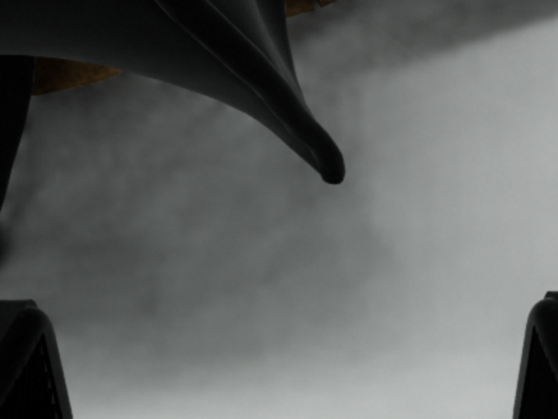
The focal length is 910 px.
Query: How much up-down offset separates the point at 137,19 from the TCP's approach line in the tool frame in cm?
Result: Roughly 3.2 centimetres up.
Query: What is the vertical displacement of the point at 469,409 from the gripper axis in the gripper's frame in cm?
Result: Target offset 5.6 centimetres down.
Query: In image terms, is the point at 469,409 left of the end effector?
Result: no
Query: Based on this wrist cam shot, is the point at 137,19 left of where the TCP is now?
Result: yes
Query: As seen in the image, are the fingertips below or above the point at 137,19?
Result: The fingertips appear below the point at 137,19 in the image.
